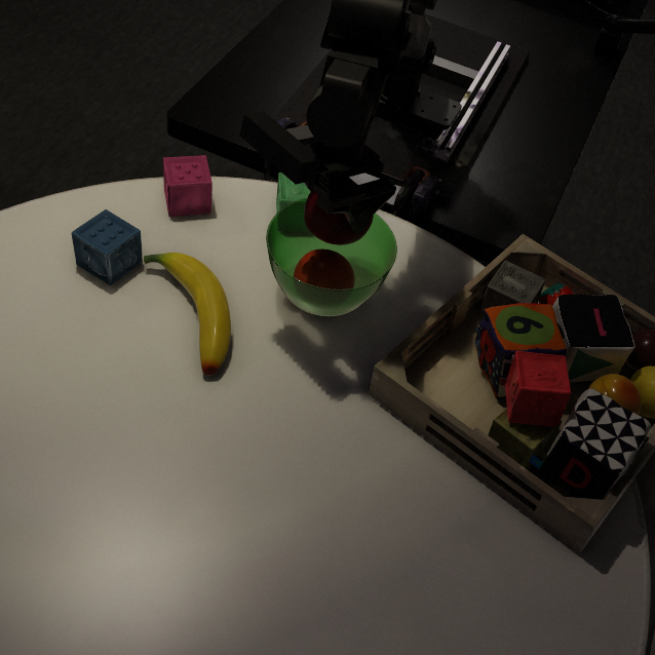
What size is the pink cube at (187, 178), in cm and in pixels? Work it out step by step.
Real size ≈ 7.6 cm
Edges: (186, 156), (189, 215)
Size in pixels = √((189 - 186)² + (215 - 156)²) = 59 px
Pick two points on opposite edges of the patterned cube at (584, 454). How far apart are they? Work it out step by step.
Real size ≈ 10.8 cm
Edges: (561, 488), (620, 405)
Size in pixels = √((620 - 561)² + (488 - 405)²) = 102 px
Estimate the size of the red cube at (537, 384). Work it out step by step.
Real size ≈ 7.5 cm
Edges: (534, 424), (541, 353)
Size in pixels = √((541 - 534)² + (424 - 353)²) = 71 px
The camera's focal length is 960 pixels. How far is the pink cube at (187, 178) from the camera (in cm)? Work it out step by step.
Distance from the camera = focal length · real size / size in pixels = 960 · 7.6 / 59 = 123.7 cm
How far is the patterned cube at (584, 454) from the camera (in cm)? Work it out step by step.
Distance from the camera = focal length · real size / size in pixels = 960 · 10.8 / 102 = 101.6 cm
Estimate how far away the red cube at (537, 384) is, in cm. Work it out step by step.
Distance from the camera = focal length · real size / size in pixels = 960 · 7.5 / 71 = 101.4 cm
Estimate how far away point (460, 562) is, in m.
0.947
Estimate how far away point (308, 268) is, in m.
1.099
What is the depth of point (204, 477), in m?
0.966
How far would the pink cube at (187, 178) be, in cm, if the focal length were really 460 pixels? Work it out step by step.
Distance from the camera = focal length · real size / size in pixels = 460 · 7.6 / 59 = 59.3 cm
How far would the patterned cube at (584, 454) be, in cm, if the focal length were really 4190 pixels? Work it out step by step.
Distance from the camera = focal length · real size / size in pixels = 4190 · 10.8 / 102 = 443.6 cm
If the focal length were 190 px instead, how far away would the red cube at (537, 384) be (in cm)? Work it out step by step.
Distance from the camera = focal length · real size / size in pixels = 190 · 7.5 / 71 = 20.1 cm
